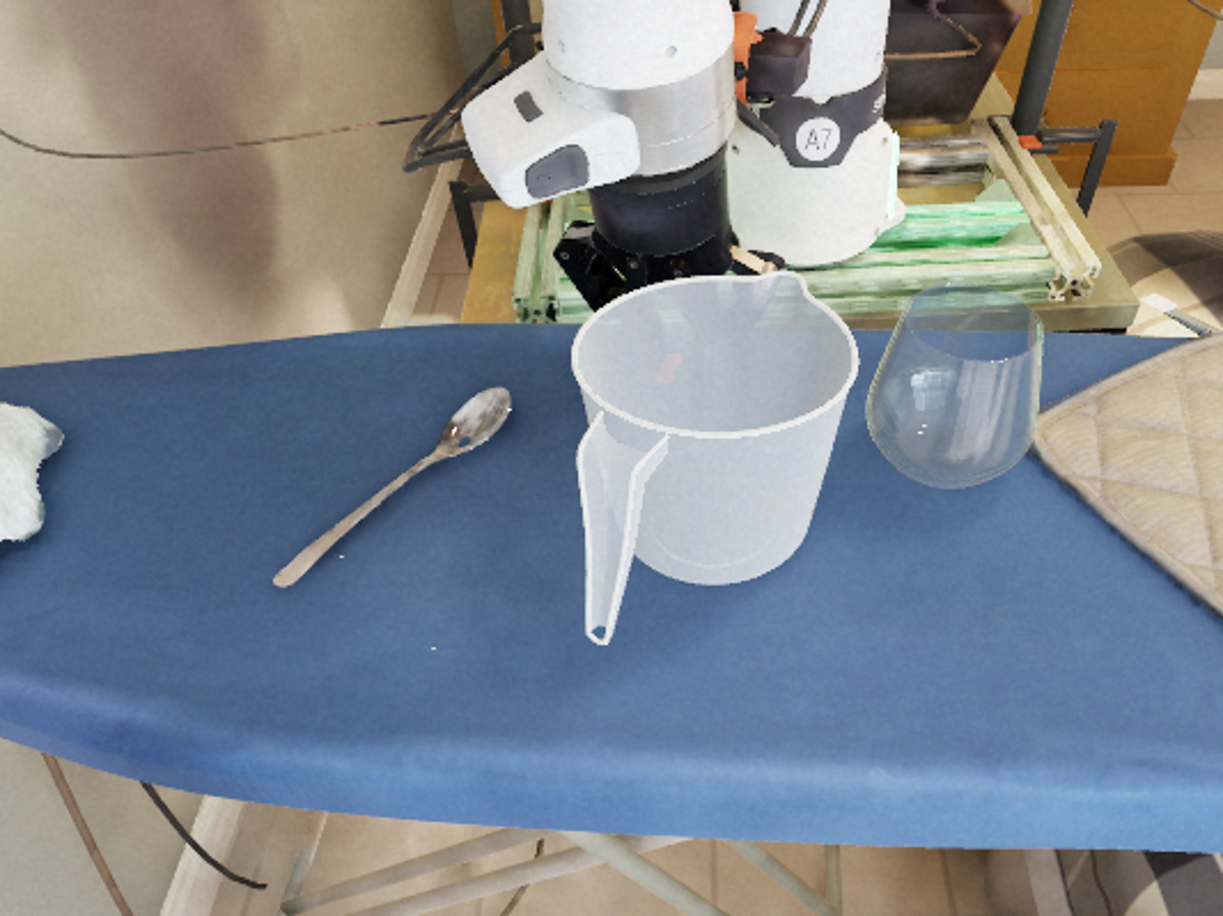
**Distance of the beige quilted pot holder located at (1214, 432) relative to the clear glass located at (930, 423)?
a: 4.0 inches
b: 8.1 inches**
b: 8.1 inches

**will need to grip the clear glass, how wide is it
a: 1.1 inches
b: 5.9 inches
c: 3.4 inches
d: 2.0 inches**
c: 3.4 inches

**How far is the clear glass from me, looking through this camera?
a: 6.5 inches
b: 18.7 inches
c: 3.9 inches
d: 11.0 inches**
b: 18.7 inches

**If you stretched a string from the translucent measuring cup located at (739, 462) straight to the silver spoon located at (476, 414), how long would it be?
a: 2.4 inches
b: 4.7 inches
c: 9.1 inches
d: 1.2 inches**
c: 9.1 inches

